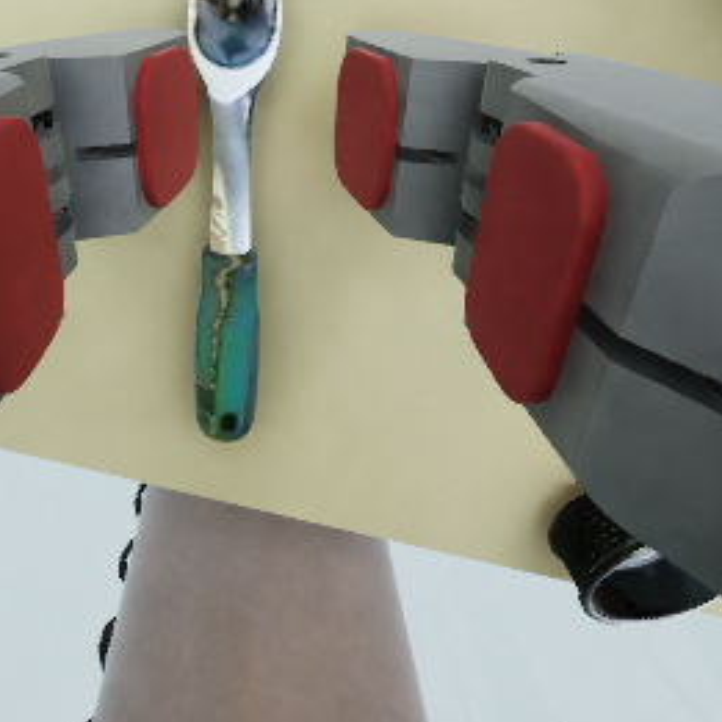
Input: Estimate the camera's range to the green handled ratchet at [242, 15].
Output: Estimated at 11.0 cm.
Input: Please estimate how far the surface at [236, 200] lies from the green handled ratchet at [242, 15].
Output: Just about 5.1 cm.
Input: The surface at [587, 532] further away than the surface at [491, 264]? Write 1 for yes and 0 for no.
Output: 1
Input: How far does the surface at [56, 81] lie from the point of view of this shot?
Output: Maybe 7.6 cm.
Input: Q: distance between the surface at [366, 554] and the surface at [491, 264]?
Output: approx 26.9 cm
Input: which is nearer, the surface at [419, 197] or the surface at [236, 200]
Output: The surface at [419, 197] is in front.
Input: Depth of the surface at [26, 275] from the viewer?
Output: About 6.0 cm.
